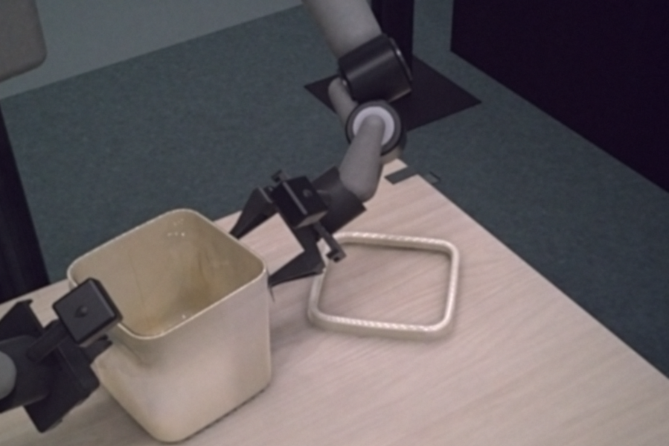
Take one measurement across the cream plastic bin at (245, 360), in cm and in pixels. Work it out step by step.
True size ≈ 15.3 cm
Edge pixels: (125, 408), (269, 361)
Size in pixels = √((269 - 125)² + (408 - 361)²) = 151 px
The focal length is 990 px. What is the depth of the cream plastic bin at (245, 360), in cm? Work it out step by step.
Distance = focal length × true size / size in pixels = 990 × 15.3 / 151 = 100.3 cm
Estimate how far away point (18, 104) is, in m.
2.681
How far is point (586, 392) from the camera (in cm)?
99.8
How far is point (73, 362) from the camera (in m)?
0.839
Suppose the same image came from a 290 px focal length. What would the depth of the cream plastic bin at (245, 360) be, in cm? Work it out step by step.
Distance = focal length × true size / size in pixels = 290 × 15.3 / 151 = 29.4 cm
